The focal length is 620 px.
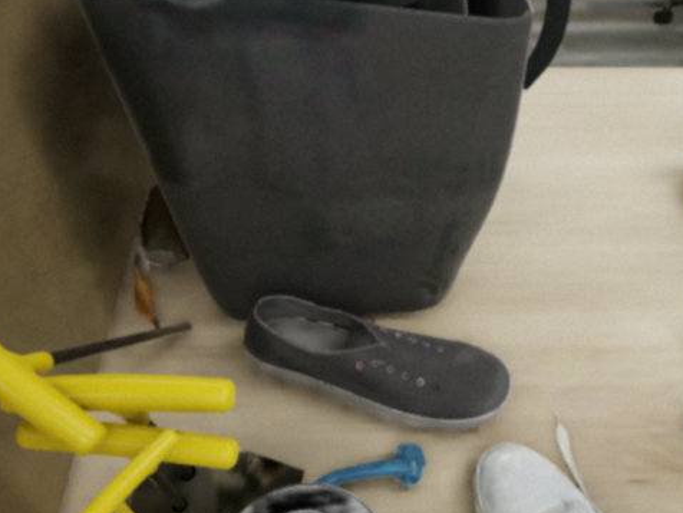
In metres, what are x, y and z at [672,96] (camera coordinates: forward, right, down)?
(0.811, 0.452, -0.215)

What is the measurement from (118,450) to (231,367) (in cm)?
24.2

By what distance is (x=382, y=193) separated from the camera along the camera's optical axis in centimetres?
49.3

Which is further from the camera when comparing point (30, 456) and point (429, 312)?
point (429, 312)

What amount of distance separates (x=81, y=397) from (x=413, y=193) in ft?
0.902

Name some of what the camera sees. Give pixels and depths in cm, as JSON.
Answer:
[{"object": "dark grey fabric bin", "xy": [382, 150], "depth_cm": 46.5}, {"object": "dark grey shoe", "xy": [380, 381], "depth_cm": 52.3}]

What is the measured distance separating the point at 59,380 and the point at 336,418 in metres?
0.262

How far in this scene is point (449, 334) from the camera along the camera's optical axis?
1.980 ft

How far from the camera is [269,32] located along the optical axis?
41.7 centimetres

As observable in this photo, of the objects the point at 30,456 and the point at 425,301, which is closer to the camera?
the point at 30,456

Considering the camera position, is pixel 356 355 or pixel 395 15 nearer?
pixel 395 15

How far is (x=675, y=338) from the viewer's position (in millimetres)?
583

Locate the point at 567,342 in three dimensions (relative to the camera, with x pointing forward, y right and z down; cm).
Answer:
(58.8, 22.6, 8.6)

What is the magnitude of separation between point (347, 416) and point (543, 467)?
17.7cm

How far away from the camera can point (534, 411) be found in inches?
21.50

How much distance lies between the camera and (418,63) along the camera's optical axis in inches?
16.47

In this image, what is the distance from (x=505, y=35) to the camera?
40.0 centimetres

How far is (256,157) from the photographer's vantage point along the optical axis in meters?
0.481
